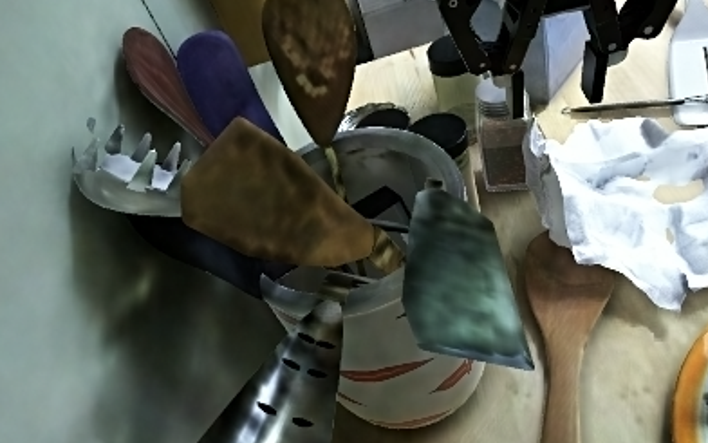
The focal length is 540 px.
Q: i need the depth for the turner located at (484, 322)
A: 18.9 cm.
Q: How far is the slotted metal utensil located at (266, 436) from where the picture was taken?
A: 18.0 cm.
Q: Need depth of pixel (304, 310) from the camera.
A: 28.2 cm.
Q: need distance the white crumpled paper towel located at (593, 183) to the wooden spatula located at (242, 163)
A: 39.1 cm.
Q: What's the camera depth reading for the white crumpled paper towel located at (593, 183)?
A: 49.8 cm.
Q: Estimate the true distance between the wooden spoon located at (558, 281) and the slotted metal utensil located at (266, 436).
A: 32.5 cm.
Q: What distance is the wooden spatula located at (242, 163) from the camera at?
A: 19.9 cm.
